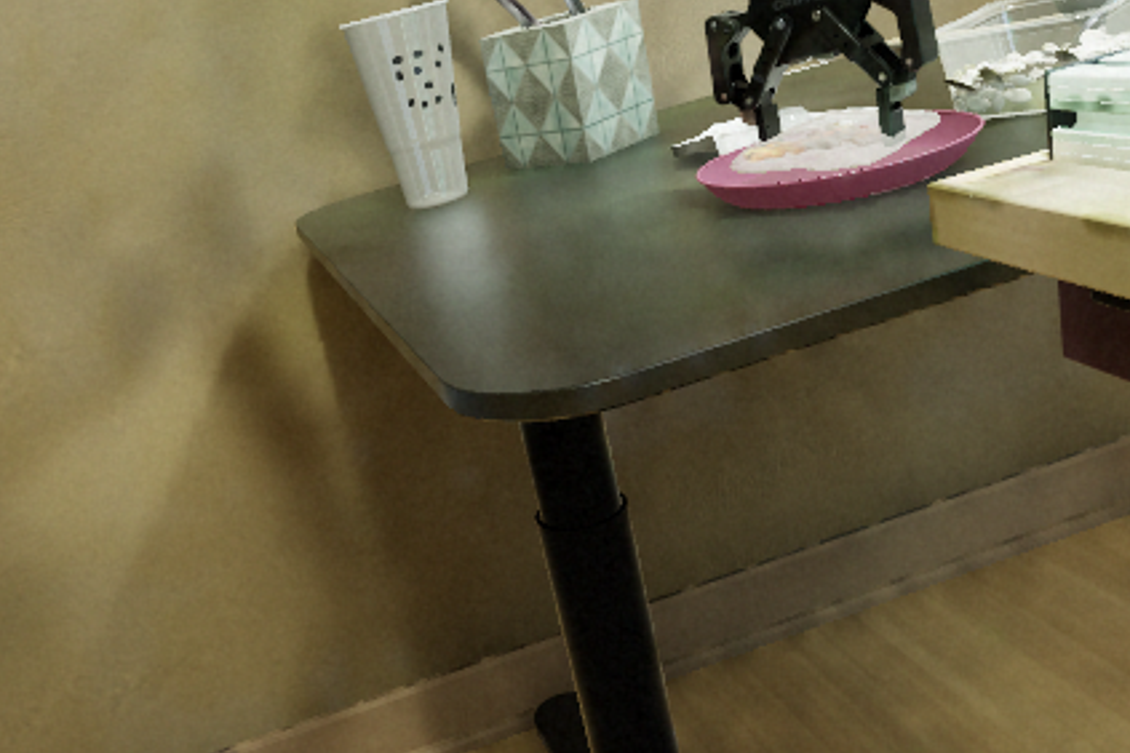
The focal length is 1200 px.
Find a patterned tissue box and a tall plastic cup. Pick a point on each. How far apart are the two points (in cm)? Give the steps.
Patterned tissue box: at (565, 62), depth ≈ 110.1 cm
Tall plastic cup: at (418, 73), depth ≈ 104.3 cm
Difference across the image ≈ 13.6 cm
Depth difference = 110.1 − 104.3 = 5.8 cm
Distance = √(difference across the image² + depth difference²) = √(13.6² + 5.8²) = 14.8 cm
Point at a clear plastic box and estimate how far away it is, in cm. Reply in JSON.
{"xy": [1011, 36], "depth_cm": 84.0}
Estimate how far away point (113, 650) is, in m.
1.384
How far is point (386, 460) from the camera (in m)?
1.395
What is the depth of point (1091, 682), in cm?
134.6
